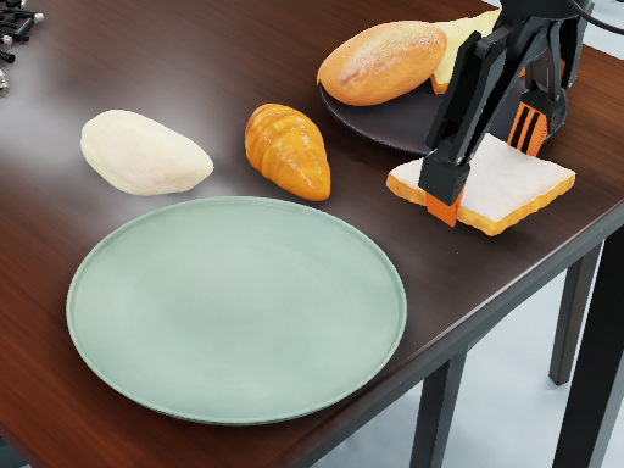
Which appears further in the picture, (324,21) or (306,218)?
(324,21)

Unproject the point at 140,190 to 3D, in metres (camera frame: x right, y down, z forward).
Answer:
(-0.152, -0.038, 0.950)

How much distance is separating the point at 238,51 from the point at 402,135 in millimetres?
239

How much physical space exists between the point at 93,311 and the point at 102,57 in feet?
1.384

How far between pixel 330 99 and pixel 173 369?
39.9cm

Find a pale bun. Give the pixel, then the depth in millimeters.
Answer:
(165, 155), 930 millimeters

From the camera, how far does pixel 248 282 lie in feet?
2.832

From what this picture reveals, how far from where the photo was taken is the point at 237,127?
1.055 meters

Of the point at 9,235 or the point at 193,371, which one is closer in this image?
the point at 193,371

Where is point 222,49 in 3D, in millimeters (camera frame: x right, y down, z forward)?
(-99, -204, 1181)

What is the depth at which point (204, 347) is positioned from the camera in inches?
31.53

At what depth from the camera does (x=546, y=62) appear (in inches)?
33.91

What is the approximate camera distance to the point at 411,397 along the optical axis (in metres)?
1.813

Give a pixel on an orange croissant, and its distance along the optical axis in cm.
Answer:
(276, 129), 96.6 cm

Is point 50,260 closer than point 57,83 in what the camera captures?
Yes

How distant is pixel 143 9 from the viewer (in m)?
1.249

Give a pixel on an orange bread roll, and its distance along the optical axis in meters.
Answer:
(367, 56), 1.056 meters

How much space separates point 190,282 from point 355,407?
0.582 ft

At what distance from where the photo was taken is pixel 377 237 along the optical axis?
36.45 inches

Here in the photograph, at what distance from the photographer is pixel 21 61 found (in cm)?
113.8
